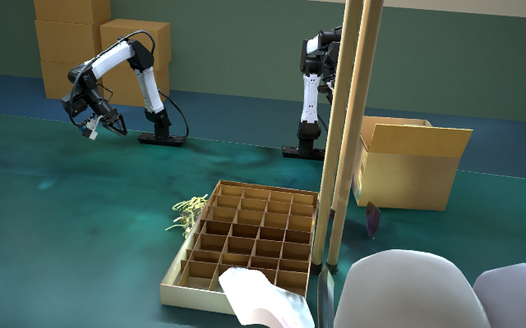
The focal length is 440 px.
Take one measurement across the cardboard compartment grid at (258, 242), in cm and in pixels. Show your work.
True size ≈ 33.2 cm
Endpoints: (194, 235), (309, 249)
Apparent size = √((309 - 194)² + (249 - 235)²) = 116 px
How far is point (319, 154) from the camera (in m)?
1.86
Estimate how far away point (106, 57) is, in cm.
154.8
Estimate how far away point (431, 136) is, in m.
1.42
